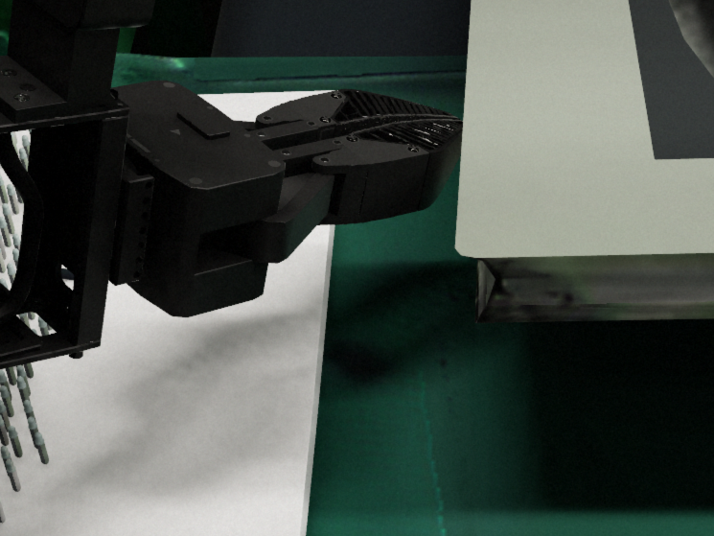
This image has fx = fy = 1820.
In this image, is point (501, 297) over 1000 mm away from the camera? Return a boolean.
false
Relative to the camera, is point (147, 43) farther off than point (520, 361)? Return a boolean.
true
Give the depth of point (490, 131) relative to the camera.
737 mm
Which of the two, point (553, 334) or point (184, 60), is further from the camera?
point (184, 60)
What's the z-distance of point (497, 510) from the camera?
722 mm
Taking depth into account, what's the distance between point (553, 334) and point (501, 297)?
136 mm
